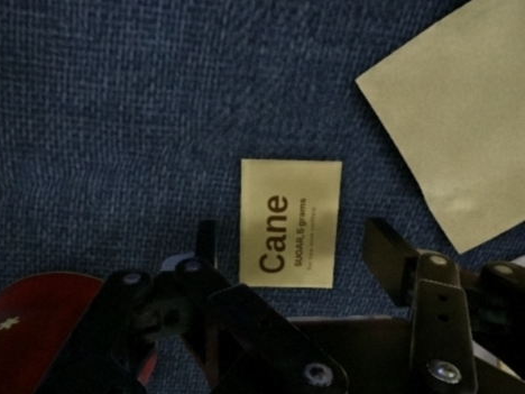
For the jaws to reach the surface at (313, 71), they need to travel 0.9cm right, 7.2cm up and 0.6cm forward.
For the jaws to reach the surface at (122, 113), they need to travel 7.3cm left, 5.5cm up and 0.7cm forward.
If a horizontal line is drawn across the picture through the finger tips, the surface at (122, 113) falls above it.
